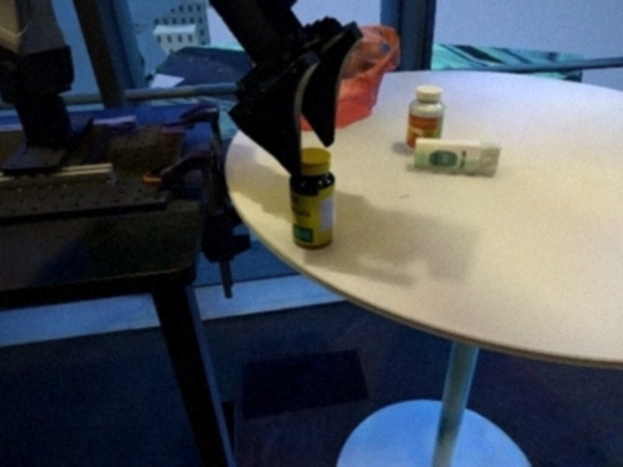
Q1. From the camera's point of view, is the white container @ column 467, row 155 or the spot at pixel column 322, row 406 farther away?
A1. the spot at pixel column 322, row 406

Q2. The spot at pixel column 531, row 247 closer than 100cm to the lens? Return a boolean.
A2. true

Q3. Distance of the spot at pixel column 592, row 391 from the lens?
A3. 160.1cm

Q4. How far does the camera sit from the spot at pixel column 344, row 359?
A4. 178.2cm

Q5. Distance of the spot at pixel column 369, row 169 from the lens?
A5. 70.8cm

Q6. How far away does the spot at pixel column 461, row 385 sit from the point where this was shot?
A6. 106.5cm

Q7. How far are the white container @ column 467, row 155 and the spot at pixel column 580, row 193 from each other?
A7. 16.0cm

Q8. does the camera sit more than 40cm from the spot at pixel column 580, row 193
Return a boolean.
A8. true

